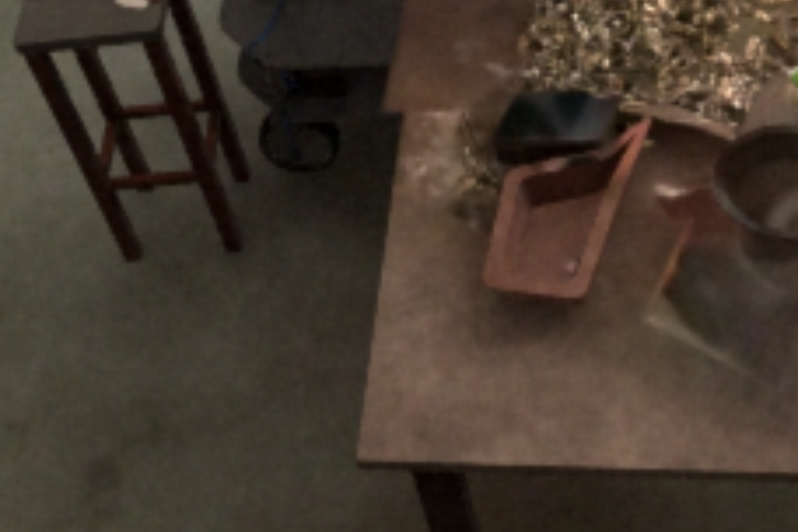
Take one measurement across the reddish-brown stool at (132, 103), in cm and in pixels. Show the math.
Actual span ~ 32.3 cm
Edges: (59, 128), (216, 75)
Span in the image = sqrt((216 - 59)**2 + (128 - 75)**2) = 166 px
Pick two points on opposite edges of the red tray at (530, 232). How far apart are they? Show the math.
Actual span ~ 14.2 cm
Edges: (504, 179), (615, 221)
Span in the image = sqrt((615 - 504)**2 + (221 - 179)**2) = 119 px
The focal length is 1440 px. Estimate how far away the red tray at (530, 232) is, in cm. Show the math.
Distance = focal length * actual span / span in the image = 1440 * 14.2 / 119 = 171.8 cm
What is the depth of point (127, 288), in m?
2.837
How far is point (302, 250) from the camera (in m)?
2.837
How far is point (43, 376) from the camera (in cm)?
272.8
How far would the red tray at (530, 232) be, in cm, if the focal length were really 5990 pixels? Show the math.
Distance = focal length * actual span / span in the image = 5990 * 14.2 / 119 = 714.8 cm
